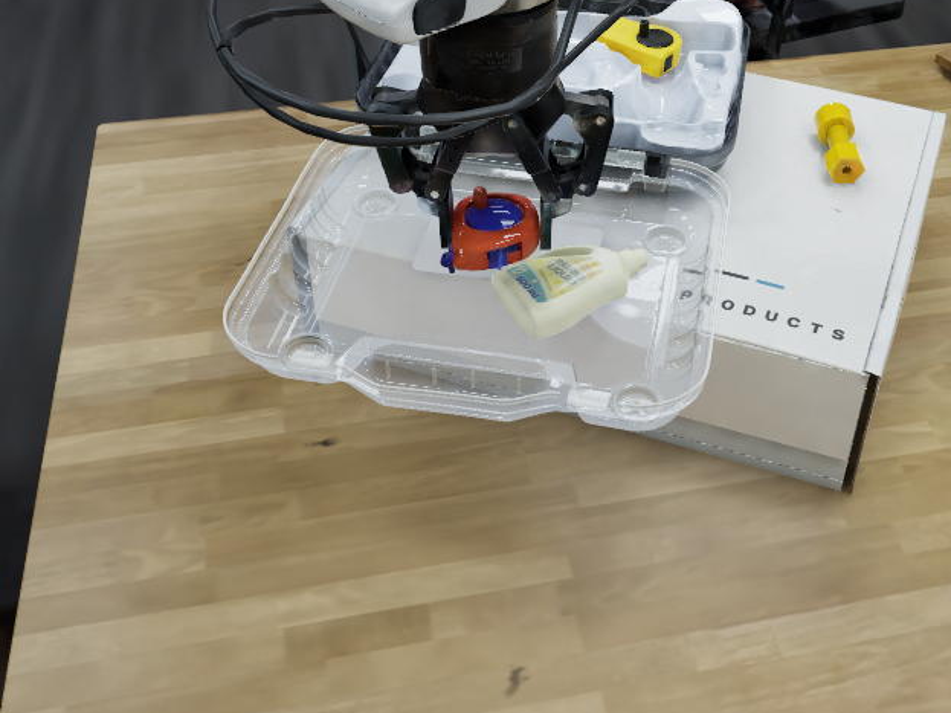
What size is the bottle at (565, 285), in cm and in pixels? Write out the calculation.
Real size ~ 9.8 cm
Opposite edges: (508, 310), (644, 251)
Apparent size = sqrt((644 - 508)**2 + (310 - 251)**2) = 148 px
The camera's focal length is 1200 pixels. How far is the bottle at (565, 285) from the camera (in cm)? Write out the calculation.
Depth = focal length * real size / apparent size = 1200 * 9.8 / 148 = 79.5 cm
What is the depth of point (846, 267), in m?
0.83
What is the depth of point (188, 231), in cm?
102.0
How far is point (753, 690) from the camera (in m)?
0.71
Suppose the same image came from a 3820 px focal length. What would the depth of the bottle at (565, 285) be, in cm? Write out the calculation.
Depth = focal length * real size / apparent size = 3820 * 9.8 / 148 = 252.9 cm
